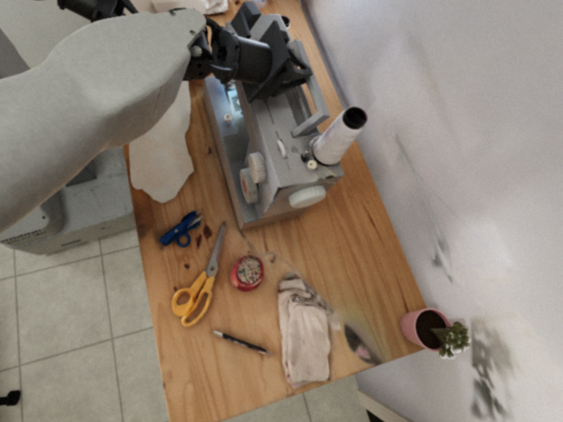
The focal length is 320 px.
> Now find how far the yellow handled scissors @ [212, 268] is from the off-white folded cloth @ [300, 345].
0.248 metres
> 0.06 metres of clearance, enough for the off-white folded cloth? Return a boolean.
false
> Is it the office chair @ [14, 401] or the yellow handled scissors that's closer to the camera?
the yellow handled scissors
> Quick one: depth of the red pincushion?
0.684 metres
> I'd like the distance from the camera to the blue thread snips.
0.741 metres
